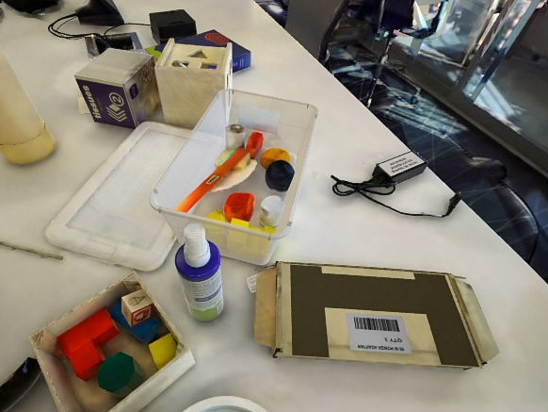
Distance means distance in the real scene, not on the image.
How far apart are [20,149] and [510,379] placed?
872 millimetres

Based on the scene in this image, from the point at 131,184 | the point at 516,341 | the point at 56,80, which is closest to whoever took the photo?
the point at 516,341

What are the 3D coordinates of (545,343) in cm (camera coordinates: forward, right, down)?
(46.1, 38.7, 19.7)

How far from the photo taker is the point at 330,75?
924 millimetres

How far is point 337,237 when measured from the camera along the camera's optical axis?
1.787 feet

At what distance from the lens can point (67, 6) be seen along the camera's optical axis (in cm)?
110.7

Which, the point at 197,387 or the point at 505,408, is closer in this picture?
the point at 197,387

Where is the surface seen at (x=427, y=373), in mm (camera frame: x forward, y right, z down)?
(416, 202, 221)

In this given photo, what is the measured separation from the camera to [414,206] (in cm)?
61.2

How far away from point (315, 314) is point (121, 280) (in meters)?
0.26

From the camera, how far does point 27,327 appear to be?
0.40 metres

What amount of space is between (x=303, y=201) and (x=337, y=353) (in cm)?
28.5

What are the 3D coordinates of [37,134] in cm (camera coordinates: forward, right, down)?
(56.4, -45.7, -13.8)

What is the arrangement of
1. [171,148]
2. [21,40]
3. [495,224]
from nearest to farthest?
[171,148]
[21,40]
[495,224]

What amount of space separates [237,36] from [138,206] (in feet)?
2.60

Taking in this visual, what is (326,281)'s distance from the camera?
43.6 cm

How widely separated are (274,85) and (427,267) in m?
0.61

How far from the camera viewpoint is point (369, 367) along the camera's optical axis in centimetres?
41.3

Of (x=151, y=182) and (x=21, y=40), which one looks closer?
(x=151, y=182)

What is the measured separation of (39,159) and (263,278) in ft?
1.70

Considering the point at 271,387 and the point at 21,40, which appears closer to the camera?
the point at 271,387

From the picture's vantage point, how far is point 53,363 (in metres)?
0.34

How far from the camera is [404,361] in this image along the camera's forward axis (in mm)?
382
